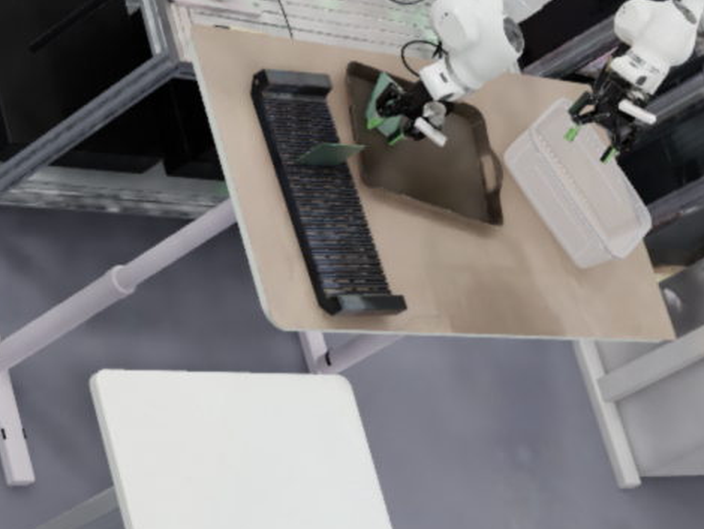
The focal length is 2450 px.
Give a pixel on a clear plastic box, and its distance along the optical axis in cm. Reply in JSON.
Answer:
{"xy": [541, 168], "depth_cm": 493.2}

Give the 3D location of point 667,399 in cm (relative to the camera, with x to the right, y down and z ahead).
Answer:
(81.2, 34.7, 633.9)

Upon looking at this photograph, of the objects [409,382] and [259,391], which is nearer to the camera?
[259,391]

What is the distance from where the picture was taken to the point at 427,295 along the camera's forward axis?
4.62 meters

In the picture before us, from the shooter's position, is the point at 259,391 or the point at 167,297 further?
the point at 167,297

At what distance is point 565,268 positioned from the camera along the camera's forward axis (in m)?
4.99

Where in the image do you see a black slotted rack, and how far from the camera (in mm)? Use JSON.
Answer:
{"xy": [306, 95], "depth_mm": 4570}

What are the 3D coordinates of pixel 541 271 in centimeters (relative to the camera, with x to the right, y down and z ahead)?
(37.9, 1.5, 492.3)

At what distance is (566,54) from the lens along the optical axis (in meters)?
6.42

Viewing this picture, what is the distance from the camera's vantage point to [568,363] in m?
6.44

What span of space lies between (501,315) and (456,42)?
0.57 m

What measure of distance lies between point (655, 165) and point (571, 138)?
1.46m

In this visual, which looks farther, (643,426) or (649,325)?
(643,426)

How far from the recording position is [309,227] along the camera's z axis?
441.5cm

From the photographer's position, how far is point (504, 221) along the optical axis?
4905 millimetres

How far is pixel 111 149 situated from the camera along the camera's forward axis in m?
5.21

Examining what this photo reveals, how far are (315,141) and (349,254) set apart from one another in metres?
0.23

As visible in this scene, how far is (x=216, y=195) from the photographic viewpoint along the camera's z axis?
551.9cm

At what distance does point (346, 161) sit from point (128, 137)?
2.607 feet
